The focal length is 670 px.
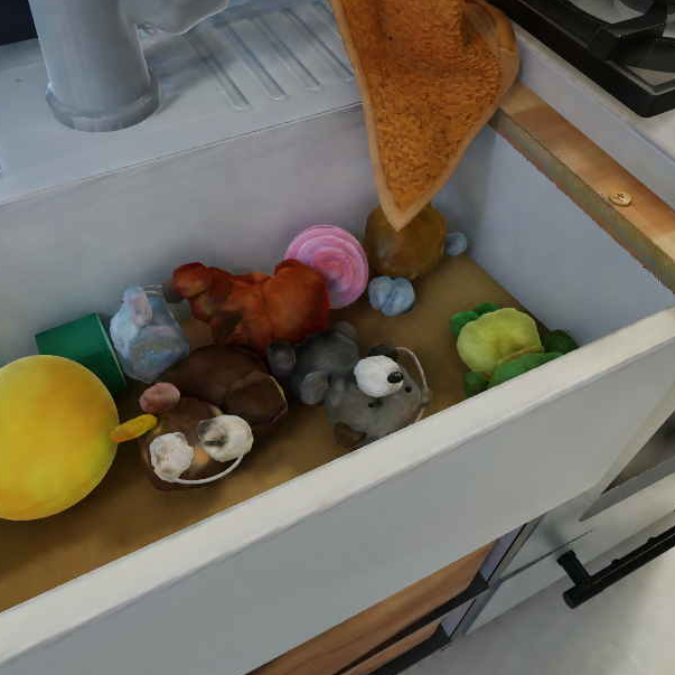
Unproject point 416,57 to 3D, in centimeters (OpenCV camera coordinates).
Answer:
(3.7, -12.9, 30.8)

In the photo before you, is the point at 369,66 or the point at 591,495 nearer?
the point at 369,66

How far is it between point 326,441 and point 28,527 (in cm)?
12.9

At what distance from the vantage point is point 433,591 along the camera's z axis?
18.43 inches

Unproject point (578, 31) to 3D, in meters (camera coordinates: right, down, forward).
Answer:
(0.111, -0.141, 0.309)

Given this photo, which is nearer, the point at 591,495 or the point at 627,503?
the point at 591,495

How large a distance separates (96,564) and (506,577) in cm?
37.8

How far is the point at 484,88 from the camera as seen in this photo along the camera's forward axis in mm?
304

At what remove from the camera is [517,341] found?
0.307 m

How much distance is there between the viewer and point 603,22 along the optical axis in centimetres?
30.1

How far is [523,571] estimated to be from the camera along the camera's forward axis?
1.799 ft

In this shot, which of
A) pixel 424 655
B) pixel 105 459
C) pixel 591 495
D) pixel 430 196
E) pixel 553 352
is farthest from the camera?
pixel 424 655

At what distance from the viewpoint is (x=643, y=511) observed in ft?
2.093

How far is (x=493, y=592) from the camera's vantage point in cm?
56.3

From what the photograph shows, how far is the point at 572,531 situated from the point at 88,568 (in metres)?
0.393

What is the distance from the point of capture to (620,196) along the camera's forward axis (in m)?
0.273

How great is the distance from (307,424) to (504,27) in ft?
0.681
